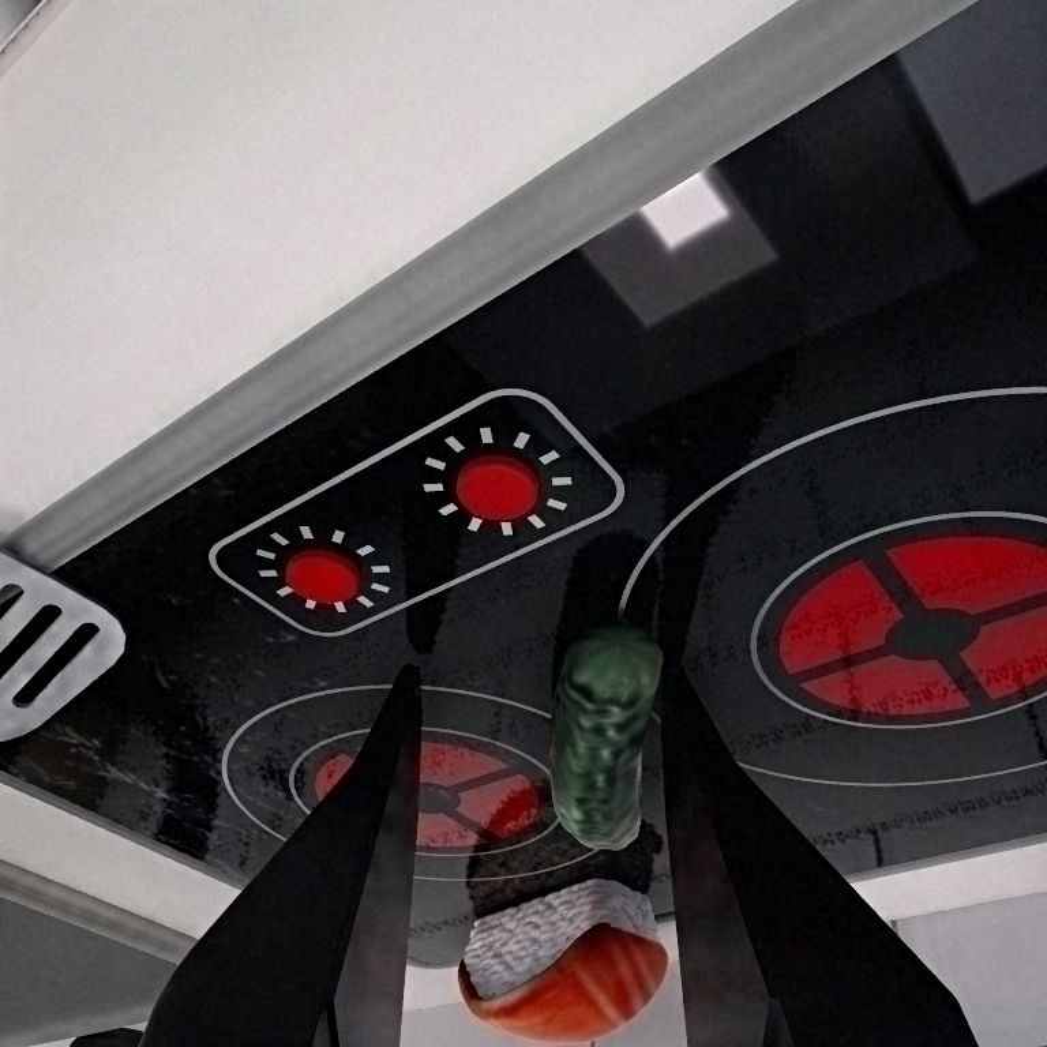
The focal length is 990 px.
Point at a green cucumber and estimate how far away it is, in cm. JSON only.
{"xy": [595, 750], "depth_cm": 16.9}
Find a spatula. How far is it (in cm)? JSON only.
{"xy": [107, 644], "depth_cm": 17.5}
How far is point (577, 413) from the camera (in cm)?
13.5
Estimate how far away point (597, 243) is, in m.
0.115
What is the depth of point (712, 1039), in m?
0.144
